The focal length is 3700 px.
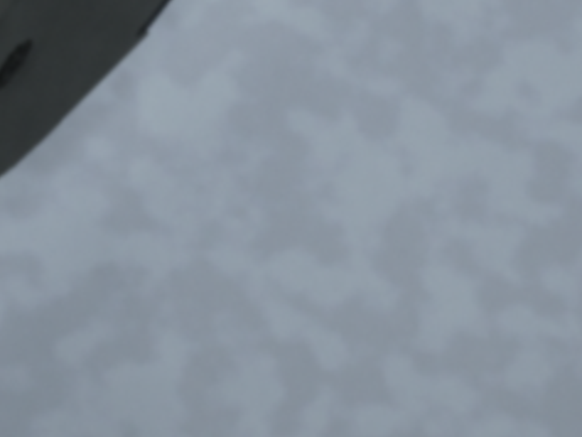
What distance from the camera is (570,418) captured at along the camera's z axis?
0.39 metres

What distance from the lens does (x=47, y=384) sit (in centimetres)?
38.6

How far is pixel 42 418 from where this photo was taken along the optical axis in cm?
38.4

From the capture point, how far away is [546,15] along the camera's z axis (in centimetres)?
41.9

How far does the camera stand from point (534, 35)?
1.368 ft

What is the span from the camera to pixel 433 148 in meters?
0.41

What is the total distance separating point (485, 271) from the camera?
1.312 feet

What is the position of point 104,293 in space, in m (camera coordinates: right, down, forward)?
(-0.020, 0.008, 0.393)

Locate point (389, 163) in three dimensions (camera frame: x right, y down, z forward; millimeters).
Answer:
(11, -6, 406)

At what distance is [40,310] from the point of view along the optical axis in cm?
39.1

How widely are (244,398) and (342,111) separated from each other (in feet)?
0.13

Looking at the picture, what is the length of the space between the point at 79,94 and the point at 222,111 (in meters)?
0.08

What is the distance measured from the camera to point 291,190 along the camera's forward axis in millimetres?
402

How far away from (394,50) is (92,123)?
3.6 centimetres

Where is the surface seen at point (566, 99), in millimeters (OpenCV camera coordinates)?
(31, -13, 413)
